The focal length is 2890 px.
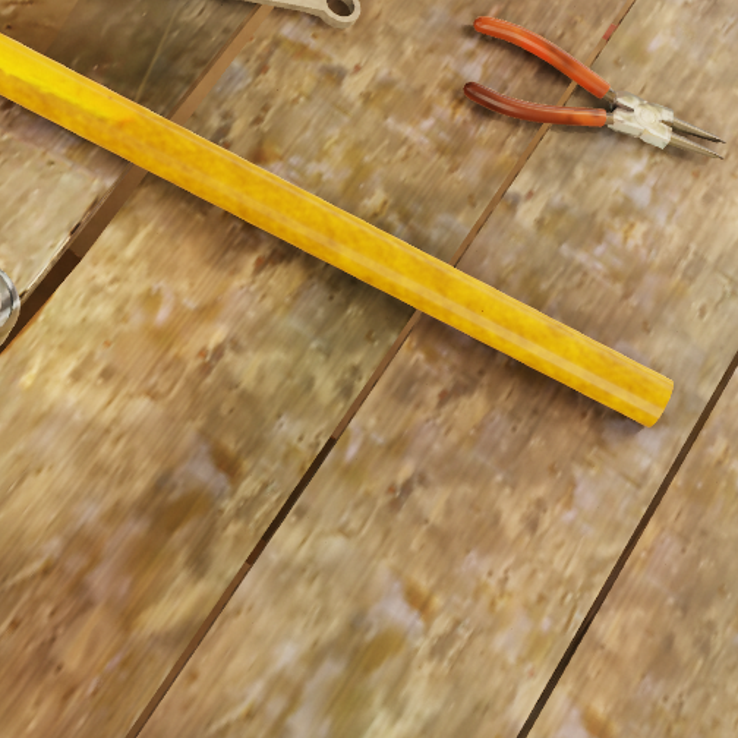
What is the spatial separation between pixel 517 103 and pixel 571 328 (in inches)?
5.42

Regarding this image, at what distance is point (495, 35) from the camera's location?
1.482 m

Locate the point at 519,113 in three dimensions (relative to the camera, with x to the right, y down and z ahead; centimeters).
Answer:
(7.6, -12.9, 145.9)

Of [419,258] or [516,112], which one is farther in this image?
[516,112]

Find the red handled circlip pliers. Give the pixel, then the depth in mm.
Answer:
[653, 122], 1489 mm

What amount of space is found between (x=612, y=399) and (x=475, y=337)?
0.238 ft

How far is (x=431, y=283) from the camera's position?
1.365 metres

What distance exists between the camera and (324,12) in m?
1.446

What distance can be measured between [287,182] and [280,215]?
0.061 feet

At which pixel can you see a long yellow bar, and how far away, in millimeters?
[245, 195], 1352 millimeters

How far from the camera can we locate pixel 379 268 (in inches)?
53.63

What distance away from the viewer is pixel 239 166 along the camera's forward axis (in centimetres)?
135.3

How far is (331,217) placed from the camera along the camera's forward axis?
1.359 m

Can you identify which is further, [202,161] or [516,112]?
[516,112]

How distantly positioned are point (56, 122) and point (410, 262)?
178mm

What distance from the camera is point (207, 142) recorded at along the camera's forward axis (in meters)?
1.354

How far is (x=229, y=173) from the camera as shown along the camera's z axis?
1350 millimetres

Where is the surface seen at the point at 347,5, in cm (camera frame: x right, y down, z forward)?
(-1.1, -18.4, 146.0)
